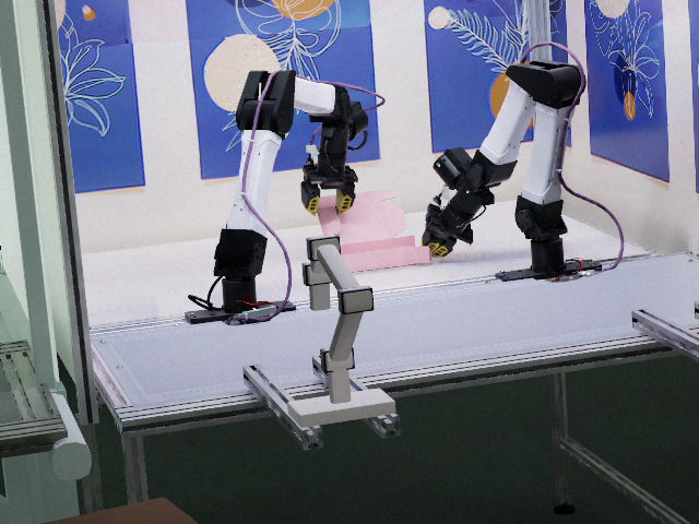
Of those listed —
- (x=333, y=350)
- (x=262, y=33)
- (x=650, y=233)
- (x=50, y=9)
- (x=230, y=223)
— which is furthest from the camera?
(x=262, y=33)

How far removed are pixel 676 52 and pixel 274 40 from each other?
0.970m

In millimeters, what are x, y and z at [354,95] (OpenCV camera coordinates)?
(11, -379, 4499)

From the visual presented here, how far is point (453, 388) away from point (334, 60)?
144.1 cm

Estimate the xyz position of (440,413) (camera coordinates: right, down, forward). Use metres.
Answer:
(0.262, 0.435, 5.691)

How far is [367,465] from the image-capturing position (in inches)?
207.47

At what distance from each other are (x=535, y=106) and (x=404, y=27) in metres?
0.769

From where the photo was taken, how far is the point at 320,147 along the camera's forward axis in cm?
399.1

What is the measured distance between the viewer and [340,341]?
2.806 m

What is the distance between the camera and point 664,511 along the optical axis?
421.3 cm

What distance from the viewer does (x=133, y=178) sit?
14.430 ft

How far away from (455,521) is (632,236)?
0.950 m

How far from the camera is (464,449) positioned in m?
5.345

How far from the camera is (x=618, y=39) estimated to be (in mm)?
4175

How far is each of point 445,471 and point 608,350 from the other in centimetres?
195.7

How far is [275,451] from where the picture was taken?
545.3 centimetres

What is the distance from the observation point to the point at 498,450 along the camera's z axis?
17.433 ft

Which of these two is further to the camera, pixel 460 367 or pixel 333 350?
pixel 460 367

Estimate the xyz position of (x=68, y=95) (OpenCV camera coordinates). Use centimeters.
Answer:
(-61.4, -36.4, 432.5)

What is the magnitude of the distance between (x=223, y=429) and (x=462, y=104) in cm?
153.7

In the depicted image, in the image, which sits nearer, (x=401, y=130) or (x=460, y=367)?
(x=460, y=367)

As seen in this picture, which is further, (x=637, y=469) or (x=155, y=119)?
(x=637, y=469)

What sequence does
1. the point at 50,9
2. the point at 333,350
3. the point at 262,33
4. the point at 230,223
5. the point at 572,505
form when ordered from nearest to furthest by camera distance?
the point at 333,350 < the point at 50,9 < the point at 230,223 < the point at 262,33 < the point at 572,505
